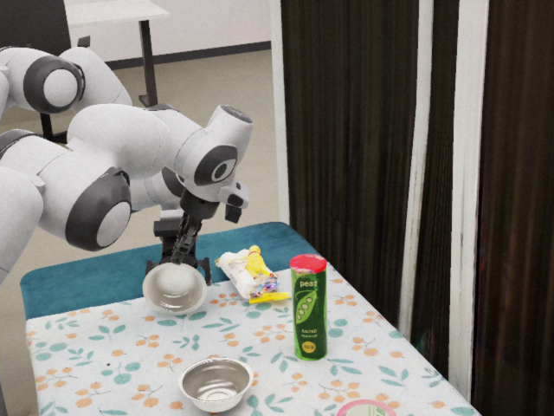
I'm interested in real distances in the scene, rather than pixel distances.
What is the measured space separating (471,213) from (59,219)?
0.836 m

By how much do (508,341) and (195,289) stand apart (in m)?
0.664

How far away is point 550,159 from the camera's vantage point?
1.419 metres

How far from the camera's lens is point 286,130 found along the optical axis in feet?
7.909

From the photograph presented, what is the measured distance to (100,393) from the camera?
1438mm

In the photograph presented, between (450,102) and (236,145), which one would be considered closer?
(236,145)

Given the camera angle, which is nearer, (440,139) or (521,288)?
(521,288)

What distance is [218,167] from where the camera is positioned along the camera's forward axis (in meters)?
1.392

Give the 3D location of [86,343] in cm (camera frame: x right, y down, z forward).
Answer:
(-38.7, 27.4, 159.0)

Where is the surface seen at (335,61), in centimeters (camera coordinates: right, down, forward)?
(16.0, -40.1, 213.9)

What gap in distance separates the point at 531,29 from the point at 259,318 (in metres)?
0.780

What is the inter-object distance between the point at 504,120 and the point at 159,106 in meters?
0.626

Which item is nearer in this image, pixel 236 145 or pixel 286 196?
pixel 236 145

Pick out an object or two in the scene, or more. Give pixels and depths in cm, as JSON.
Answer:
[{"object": "steel bowl", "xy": [179, 284], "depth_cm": 168.6}, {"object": "yellow rubber chicken", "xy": [256, 261], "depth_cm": 173.2}]

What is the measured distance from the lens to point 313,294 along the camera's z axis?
4.723ft

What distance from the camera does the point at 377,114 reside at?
2063mm

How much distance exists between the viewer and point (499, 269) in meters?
1.550

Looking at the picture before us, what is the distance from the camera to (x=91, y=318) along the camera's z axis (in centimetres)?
167.8
